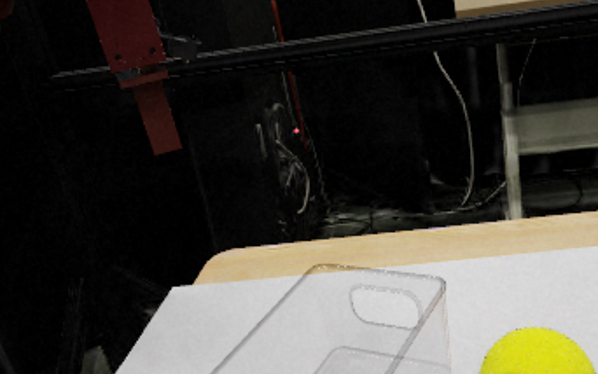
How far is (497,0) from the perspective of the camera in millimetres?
1288

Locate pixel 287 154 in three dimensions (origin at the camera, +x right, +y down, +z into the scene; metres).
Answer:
(-0.027, -0.097, 1.908)

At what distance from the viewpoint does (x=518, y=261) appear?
1.680 ft

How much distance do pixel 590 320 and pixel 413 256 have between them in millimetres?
202

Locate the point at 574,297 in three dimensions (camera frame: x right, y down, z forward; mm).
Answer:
(209, 85, 450)

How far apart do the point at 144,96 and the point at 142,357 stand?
212 mm

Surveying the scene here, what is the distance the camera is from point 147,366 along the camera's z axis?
1.652 feet

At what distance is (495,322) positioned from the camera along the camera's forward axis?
447mm

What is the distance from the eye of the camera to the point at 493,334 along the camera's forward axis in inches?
17.15

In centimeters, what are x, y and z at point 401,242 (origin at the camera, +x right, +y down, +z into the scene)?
(10.5, 5.6, 62.8)

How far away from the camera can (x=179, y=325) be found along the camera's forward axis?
1.785 feet

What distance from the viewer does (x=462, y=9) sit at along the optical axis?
1263 mm

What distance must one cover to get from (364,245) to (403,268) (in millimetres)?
98

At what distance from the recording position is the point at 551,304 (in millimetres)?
449

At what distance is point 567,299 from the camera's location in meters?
0.450
